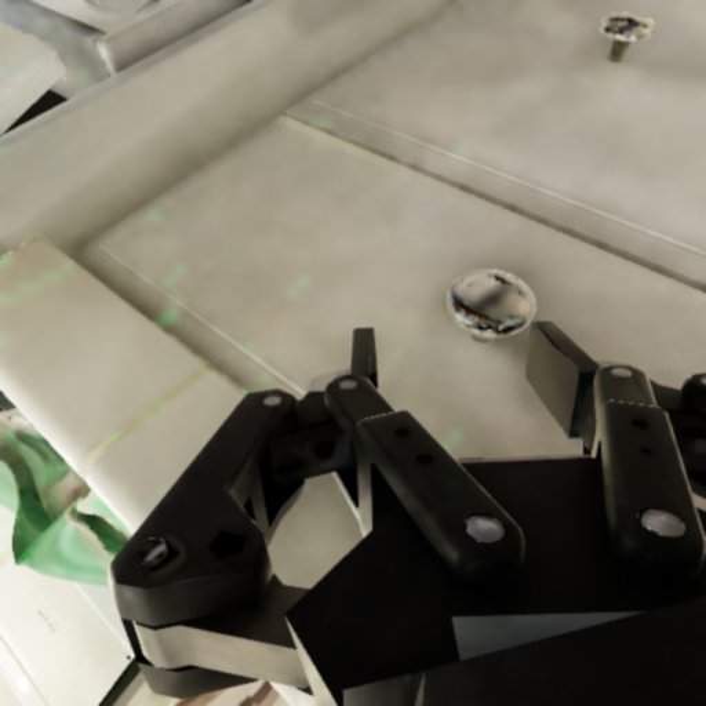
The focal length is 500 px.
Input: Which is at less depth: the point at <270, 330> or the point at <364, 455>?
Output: point at <364, 455>
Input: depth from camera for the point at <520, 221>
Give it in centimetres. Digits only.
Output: 23.7
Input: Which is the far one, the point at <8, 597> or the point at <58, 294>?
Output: point at <8, 597>
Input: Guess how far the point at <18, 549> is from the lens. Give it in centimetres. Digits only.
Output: 22.3
